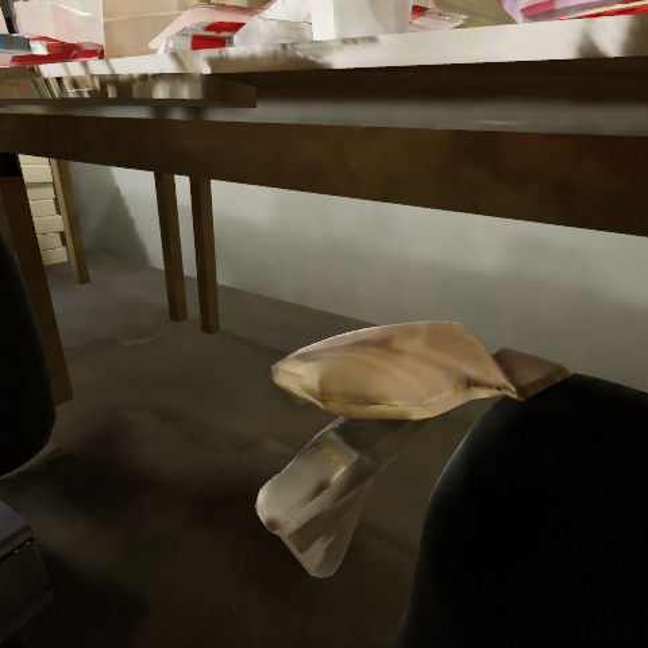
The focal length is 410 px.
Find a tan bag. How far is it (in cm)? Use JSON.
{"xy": [327, 377], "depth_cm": 16.6}
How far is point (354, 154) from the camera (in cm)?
48.3
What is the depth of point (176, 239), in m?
1.842
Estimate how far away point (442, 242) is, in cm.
180.4
